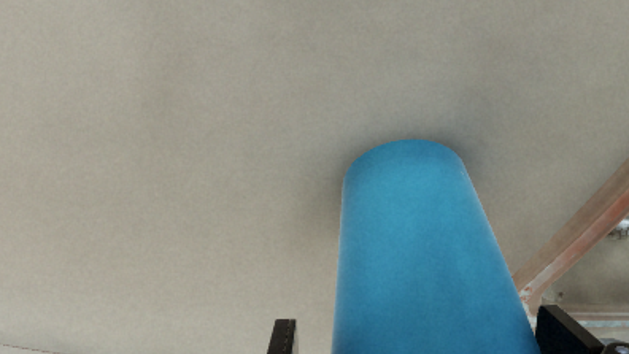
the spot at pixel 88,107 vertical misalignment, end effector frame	3 inches up
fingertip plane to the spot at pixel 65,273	4 inches
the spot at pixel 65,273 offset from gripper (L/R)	8 inches left
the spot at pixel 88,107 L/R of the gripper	left
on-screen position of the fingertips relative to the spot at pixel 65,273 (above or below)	below
